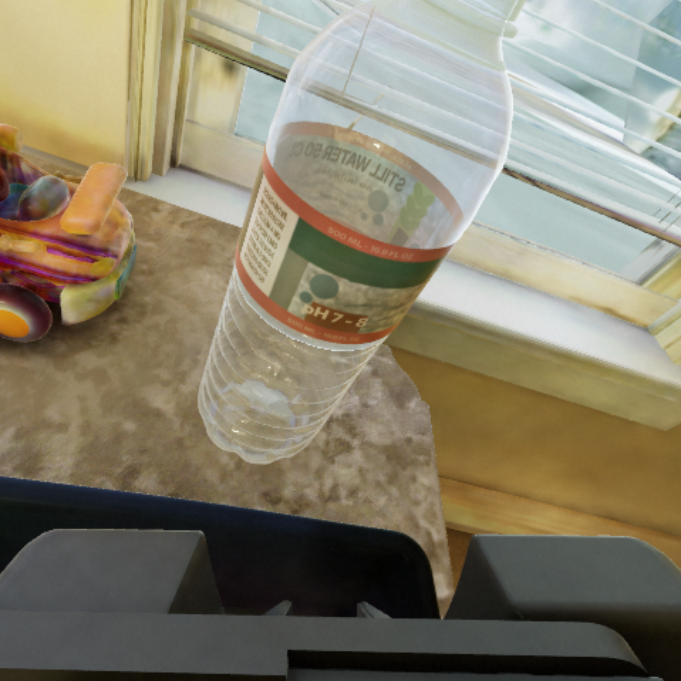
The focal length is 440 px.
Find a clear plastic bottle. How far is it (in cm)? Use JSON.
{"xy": [350, 213], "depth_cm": 10.7}
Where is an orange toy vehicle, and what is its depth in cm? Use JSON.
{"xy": [39, 238], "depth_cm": 19.2}
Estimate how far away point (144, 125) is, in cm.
36.4
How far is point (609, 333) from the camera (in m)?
0.503
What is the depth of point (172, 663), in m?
0.034
